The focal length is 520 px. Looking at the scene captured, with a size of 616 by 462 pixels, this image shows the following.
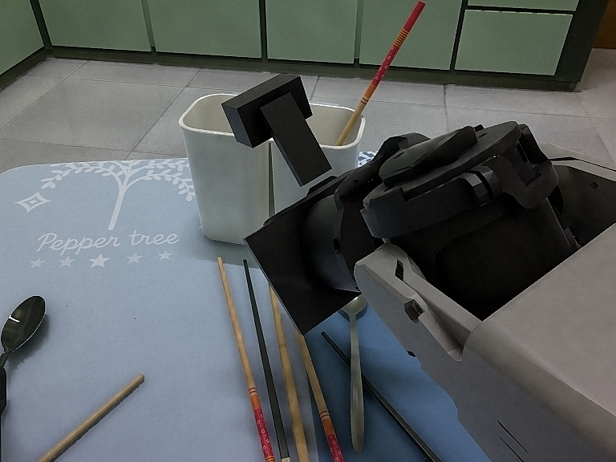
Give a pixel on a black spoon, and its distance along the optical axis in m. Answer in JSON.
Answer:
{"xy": [16, 334], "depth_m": 0.402}

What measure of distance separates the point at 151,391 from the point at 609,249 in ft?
1.05

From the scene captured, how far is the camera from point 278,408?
355 mm

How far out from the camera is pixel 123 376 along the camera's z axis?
1.248 ft

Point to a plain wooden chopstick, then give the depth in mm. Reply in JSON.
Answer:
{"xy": [292, 403], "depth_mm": 357}

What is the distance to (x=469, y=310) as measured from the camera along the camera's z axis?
17.5cm

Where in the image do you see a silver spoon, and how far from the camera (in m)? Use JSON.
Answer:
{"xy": [350, 310], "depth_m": 0.429}

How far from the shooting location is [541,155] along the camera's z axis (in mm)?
181

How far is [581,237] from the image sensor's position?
0.656 ft

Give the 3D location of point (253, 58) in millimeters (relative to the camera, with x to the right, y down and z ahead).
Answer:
(-220, -691, 2068)

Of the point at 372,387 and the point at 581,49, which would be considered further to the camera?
the point at 581,49

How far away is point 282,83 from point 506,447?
213 millimetres

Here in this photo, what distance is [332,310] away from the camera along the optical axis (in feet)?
1.00

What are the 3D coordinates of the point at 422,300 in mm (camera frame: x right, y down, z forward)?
(35, 21, 160)

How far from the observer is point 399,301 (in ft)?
0.54

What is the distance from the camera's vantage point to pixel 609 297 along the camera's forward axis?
0.13m

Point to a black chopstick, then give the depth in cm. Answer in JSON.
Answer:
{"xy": [262, 349], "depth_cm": 39.4}

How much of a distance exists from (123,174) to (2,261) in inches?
6.38

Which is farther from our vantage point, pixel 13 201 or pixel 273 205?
pixel 13 201

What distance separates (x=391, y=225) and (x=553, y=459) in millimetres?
82

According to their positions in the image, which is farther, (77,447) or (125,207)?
(125,207)
